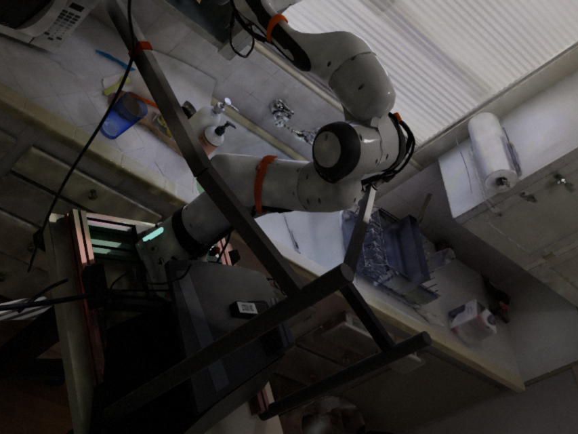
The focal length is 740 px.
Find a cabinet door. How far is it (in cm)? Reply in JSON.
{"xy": [577, 279], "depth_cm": 303.3}
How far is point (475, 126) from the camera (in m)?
2.652
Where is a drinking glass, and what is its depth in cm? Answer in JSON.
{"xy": [129, 103], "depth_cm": 212.8}
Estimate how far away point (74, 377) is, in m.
1.579
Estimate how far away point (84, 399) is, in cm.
156.8
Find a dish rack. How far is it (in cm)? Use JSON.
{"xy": [402, 268], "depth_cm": 280.5}
